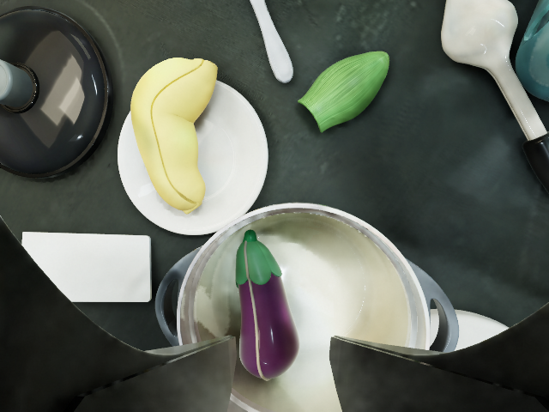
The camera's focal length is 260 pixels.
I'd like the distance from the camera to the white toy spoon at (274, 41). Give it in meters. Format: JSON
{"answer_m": 0.166}
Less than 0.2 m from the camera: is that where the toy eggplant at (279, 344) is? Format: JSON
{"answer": true}
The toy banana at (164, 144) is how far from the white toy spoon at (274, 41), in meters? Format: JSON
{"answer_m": 0.094}
